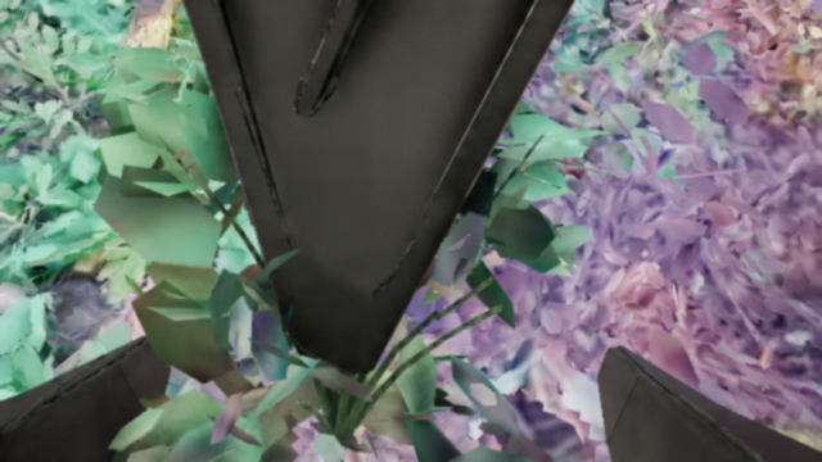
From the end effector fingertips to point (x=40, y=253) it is 23.4 centimeters.
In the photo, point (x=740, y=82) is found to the right of the gripper.
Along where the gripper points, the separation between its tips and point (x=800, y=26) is 26.0 centimeters.
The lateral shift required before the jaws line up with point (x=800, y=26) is 20.0 centimeters to the right.
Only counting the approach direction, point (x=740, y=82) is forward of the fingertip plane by 27.5 centimeters.
